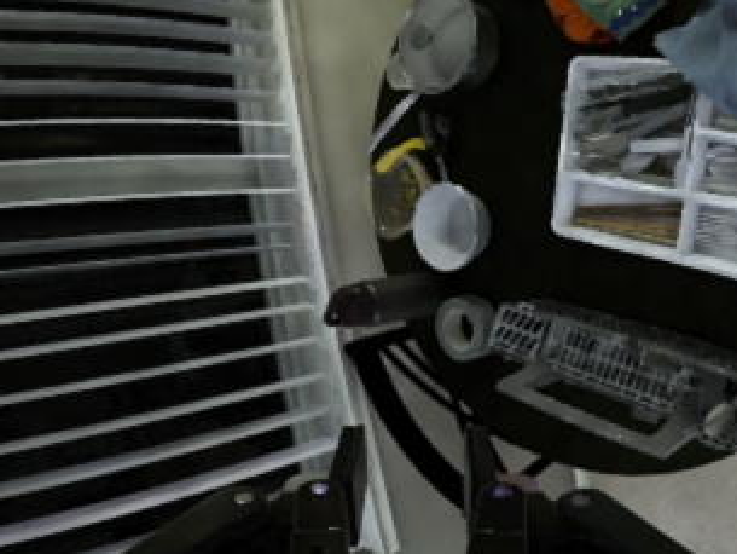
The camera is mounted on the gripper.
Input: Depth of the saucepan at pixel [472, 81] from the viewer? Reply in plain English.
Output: It's roughly 101.5 centimeters from the lens.
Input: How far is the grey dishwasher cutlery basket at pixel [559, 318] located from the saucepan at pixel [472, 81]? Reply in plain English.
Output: Close to 46.4 centimeters.
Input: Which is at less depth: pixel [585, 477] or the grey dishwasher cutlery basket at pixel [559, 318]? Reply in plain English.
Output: The closer one is the grey dishwasher cutlery basket at pixel [559, 318].
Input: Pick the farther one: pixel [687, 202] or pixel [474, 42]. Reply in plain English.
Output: The more distant is pixel [474, 42].
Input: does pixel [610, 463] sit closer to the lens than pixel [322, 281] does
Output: Yes.
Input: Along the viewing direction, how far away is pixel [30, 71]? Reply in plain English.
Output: Roughly 107.9 centimeters.
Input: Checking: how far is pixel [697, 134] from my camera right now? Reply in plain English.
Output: It's 70.3 centimeters away.
